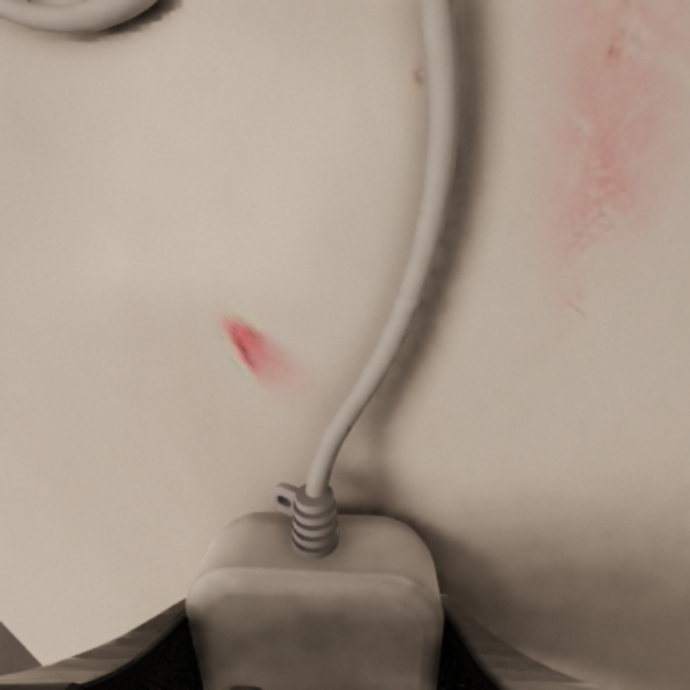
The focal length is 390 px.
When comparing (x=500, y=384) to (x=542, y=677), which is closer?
(x=542, y=677)

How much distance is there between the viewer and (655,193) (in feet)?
0.27

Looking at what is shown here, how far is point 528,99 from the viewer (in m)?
0.08

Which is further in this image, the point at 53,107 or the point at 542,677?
the point at 53,107

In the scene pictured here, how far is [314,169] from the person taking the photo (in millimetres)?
103

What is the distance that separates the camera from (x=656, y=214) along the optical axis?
0.272ft

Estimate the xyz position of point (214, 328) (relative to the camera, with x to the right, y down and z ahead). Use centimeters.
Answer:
(-4.3, -0.6, 12.8)

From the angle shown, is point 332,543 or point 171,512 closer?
point 332,543

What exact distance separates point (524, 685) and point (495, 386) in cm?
6.2

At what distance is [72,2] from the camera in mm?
110

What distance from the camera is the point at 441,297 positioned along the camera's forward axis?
0.10m

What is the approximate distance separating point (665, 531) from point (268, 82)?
0.511 ft

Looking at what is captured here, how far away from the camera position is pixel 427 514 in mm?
124

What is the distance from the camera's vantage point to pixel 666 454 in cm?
9.7

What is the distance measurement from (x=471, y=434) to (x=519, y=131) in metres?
0.08

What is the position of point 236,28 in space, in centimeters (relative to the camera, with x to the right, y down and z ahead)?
(-2.7, -8.0, 9.8)

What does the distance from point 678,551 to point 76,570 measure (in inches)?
10.08
